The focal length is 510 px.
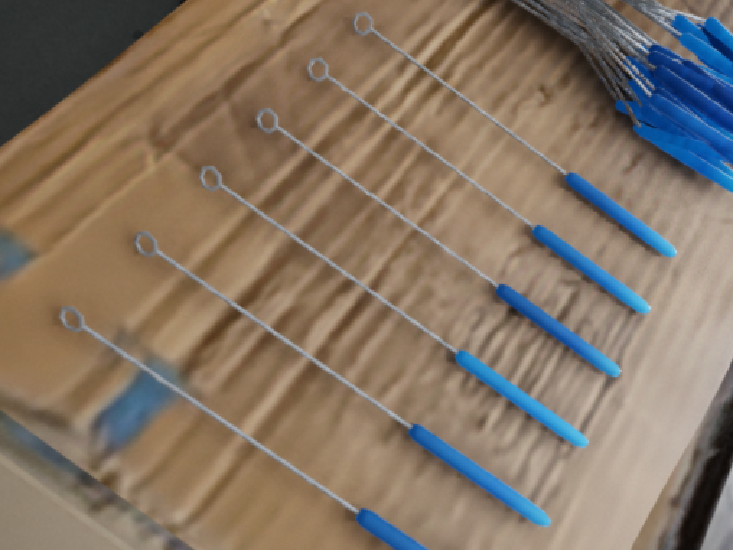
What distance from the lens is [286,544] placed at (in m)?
0.124

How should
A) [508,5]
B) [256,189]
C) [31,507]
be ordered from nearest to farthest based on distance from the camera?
[31,507] → [256,189] → [508,5]

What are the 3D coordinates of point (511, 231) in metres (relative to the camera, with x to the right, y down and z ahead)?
(0.046, -0.013, 0.156)

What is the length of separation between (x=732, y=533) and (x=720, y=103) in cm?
13.4

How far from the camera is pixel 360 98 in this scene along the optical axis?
15.9 centimetres

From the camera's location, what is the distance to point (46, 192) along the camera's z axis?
0.141m

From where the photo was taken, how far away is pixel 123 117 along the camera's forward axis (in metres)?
0.150

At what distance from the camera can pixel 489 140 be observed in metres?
0.166

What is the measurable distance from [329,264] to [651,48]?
127mm

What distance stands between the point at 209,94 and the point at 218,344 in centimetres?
7.3

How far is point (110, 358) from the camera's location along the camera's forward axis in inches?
5.15

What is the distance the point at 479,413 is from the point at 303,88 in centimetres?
11.0

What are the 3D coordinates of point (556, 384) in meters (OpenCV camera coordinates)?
(0.056, 0.032, 0.143)

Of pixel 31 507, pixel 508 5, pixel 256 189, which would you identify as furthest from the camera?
pixel 508 5

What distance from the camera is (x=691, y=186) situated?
17.3 cm

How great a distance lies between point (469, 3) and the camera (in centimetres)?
18.2

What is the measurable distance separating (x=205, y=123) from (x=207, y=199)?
0.93 inches

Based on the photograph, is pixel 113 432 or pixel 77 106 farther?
pixel 77 106

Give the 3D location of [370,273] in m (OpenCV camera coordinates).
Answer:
(0.002, 0.000, 0.146)

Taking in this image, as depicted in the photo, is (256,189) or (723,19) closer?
(256,189)

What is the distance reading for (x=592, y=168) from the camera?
0.168 meters

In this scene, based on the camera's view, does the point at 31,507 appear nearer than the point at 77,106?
Yes

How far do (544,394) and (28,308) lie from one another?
13.4 cm
